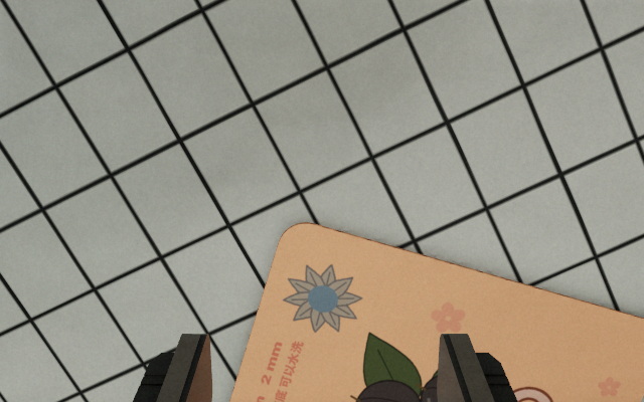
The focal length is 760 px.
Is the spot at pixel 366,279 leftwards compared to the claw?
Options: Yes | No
No
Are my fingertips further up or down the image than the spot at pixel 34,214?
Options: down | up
down
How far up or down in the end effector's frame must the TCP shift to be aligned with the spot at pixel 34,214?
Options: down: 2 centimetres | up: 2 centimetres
down: 2 centimetres
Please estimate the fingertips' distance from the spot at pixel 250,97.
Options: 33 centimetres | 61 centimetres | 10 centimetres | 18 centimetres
18 centimetres
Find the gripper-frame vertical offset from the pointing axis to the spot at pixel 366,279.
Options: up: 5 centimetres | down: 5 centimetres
down: 5 centimetres
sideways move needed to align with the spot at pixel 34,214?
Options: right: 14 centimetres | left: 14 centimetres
left: 14 centimetres
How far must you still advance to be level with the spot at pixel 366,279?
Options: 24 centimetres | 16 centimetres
16 centimetres
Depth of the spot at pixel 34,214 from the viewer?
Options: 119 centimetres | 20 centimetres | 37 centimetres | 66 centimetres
37 centimetres
